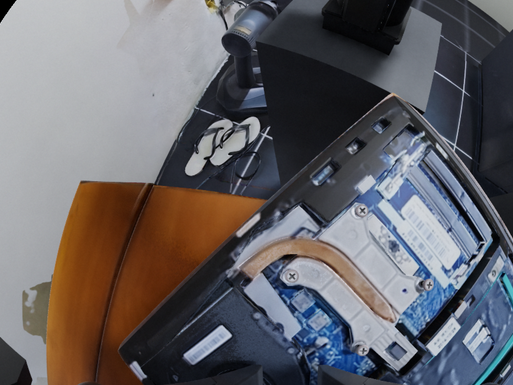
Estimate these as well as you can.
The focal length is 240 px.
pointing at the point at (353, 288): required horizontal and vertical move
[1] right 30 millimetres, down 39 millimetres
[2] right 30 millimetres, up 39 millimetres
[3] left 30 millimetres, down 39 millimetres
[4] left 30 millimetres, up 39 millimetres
2
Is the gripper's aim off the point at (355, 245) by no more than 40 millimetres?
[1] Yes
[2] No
2
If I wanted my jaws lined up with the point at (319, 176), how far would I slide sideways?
right 15 millimetres
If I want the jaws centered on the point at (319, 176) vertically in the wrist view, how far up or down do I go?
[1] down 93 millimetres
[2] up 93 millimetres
2
